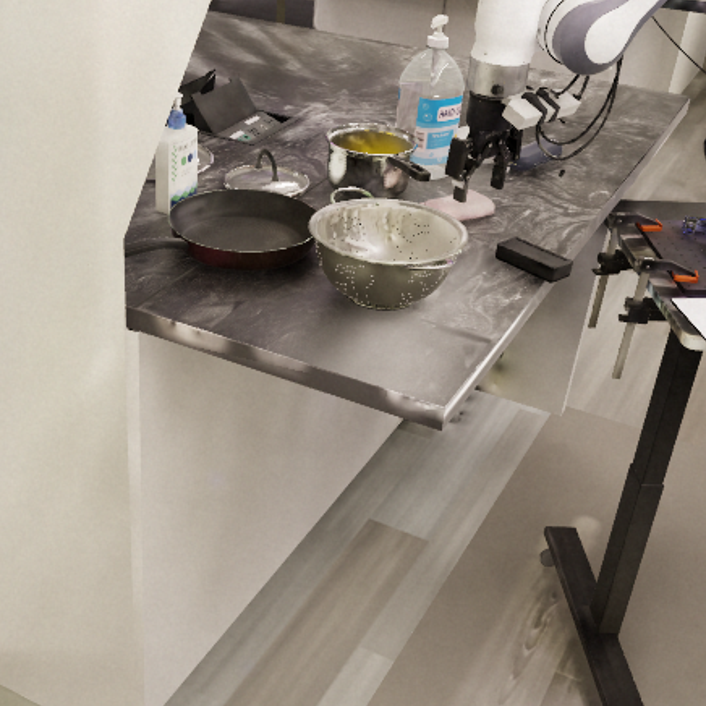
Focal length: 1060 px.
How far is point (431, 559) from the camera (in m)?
2.772
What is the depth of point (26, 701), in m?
1.354
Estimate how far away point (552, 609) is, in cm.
262.9
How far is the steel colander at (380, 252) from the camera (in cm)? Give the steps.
Actual size ~ 21.4 cm
Opposite edges: (312, 235), (450, 270)
Apparent size = sqrt((450 - 312)**2 + (270 - 235)**2) = 142 px
Distance from the camera = focal length * actual size / apparent size = 1060 * 21.4 / 142 = 159.7 cm
